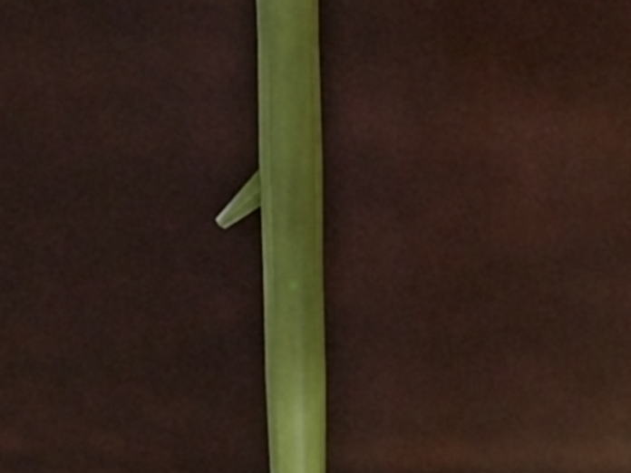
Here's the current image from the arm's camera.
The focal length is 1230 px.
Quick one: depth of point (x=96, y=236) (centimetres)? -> about 14.4 cm
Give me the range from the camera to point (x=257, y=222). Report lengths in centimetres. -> about 13.4 cm
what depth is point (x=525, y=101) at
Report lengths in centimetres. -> about 11.6 cm
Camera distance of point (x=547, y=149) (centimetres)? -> about 11.7 cm
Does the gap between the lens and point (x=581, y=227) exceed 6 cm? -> yes
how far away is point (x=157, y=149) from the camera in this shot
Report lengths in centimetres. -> about 13.6 cm
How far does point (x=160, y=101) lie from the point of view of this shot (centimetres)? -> about 13.3 cm
